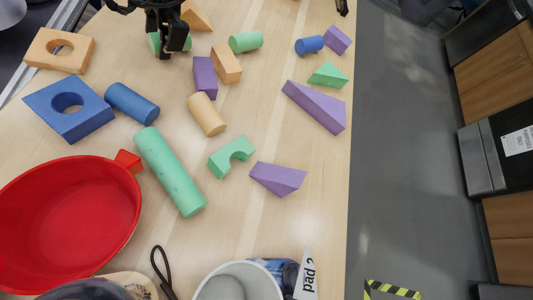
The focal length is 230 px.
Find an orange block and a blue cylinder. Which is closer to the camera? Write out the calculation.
Orange block: pixel (223, 56), depth ~ 46.6 cm
Blue cylinder: pixel (313, 41), depth ~ 58.9 cm
Comparison: 46.6 < 58.9
Closer: orange block
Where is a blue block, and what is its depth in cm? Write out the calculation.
Location: (93, 116)
Edges: (51, 127), (88, 86)
Size in pixels = sqrt((88 - 51)**2 + (127 - 86)**2) = 55 px
Physical size ~ 7.9 cm
Depth = focal length * physical size / size in pixels = 230 * 7.9 / 55 = 33.0 cm
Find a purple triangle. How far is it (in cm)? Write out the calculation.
Location: (321, 105)
Edges: (295, 82), (346, 124)
Size in pixels = sqrt((346 - 295)**2 + (124 - 82)**2) = 66 px
Physical size ~ 14.5 cm
Depth = focal length * physical size / size in pixels = 230 * 14.5 / 66 = 50.5 cm
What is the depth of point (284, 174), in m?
0.391
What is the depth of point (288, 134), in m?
0.491
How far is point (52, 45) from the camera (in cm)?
38.8
